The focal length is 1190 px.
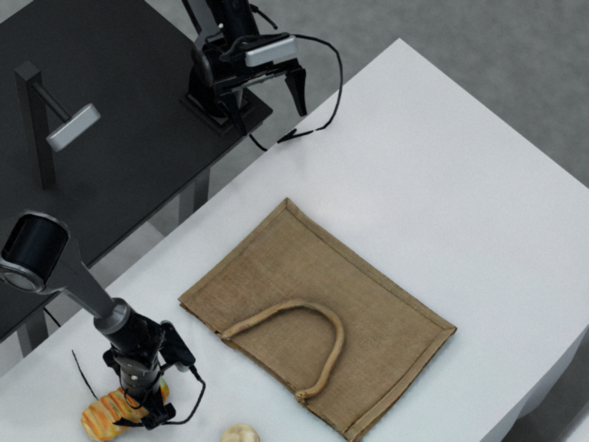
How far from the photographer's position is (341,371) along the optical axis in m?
2.019

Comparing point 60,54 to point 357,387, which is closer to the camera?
point 357,387

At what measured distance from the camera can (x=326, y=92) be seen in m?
3.210

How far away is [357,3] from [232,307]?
60.94 inches

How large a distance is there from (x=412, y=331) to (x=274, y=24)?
581 mm

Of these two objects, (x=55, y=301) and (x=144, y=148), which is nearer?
(x=144, y=148)

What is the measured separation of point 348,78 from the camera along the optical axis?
3239mm

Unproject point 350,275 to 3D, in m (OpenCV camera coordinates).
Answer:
(0.100, 0.098, 2.112)

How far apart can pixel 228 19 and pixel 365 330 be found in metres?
0.585

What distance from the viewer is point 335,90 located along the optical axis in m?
3.217

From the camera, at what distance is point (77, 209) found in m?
2.040

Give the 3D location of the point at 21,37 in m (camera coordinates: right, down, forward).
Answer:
(-0.506, -0.339, 2.194)

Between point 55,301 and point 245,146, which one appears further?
point 245,146

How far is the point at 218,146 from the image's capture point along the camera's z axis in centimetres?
212.9

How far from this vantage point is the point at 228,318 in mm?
2040

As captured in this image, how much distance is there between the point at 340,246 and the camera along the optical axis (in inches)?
84.29

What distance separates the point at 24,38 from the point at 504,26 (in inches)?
64.33

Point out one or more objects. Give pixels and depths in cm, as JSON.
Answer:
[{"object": "brown bag", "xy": [338, 298], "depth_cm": 208.5}]
